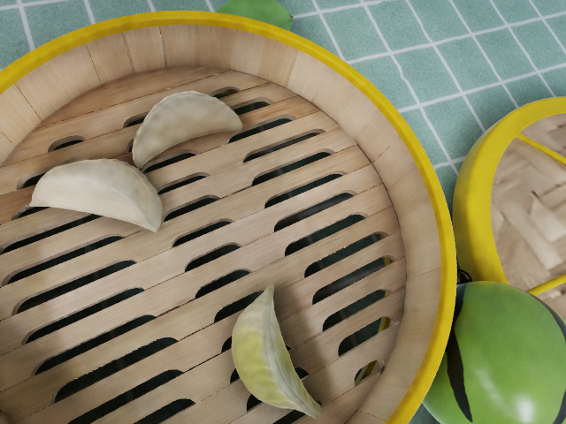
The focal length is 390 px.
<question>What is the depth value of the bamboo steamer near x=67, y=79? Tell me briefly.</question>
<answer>Looks like 189 mm.</answer>
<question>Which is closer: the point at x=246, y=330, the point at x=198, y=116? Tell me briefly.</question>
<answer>Closer: the point at x=246, y=330</answer>
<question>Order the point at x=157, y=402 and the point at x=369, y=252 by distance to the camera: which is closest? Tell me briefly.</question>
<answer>Going with the point at x=157, y=402.</answer>
